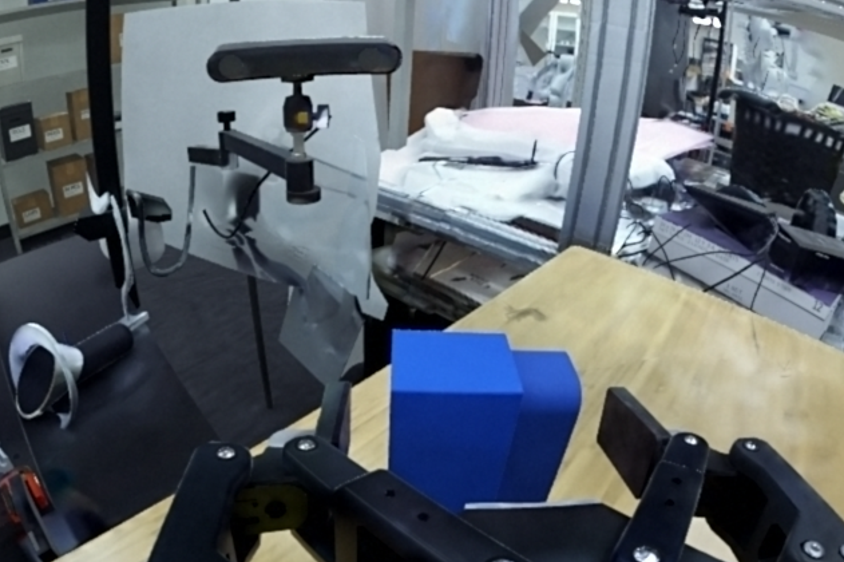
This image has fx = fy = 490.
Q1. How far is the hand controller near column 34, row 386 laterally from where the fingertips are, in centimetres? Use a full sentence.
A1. The off-center distance of the hand controller near column 34, row 386 from the gripper centerline is 34.4 centimetres to the left.

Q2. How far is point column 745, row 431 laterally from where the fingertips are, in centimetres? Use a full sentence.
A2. The off-center distance of point column 745, row 431 from the gripper centerline is 22.5 centimetres to the right.

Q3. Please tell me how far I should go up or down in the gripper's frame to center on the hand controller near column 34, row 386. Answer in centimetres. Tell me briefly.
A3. Move the gripper 8.2 centimetres down.

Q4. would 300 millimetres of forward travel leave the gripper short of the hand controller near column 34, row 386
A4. no

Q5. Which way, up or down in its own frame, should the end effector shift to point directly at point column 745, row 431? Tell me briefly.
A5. Go down.

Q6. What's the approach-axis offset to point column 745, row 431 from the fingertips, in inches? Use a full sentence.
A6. The along-axis distance from the fingertips to point column 745, row 431 works out to 3.8 inches.

